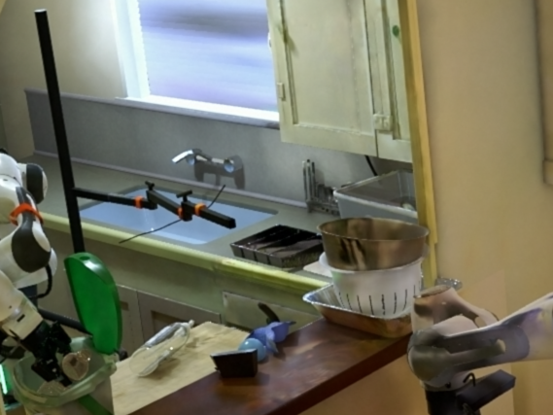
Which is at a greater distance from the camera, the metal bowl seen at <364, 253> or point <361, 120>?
Point <361, 120>
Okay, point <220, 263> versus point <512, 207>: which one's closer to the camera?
Point <512, 207>
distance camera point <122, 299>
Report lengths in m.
4.87 metres
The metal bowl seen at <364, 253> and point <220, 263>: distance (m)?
1.26 metres
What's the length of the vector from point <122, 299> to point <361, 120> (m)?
1.25 metres
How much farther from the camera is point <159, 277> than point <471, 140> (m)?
1.27 metres
